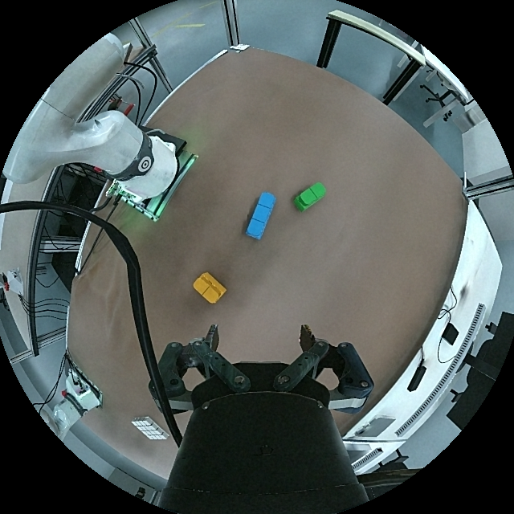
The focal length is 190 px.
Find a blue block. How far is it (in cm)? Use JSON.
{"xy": [256, 226], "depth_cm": 36.2}
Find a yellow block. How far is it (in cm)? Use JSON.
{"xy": [207, 283], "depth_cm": 37.3}
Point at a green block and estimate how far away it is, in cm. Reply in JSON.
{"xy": [306, 201], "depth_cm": 35.8}
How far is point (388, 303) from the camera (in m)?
0.41
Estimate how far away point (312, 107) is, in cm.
40.4
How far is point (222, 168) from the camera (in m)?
0.42
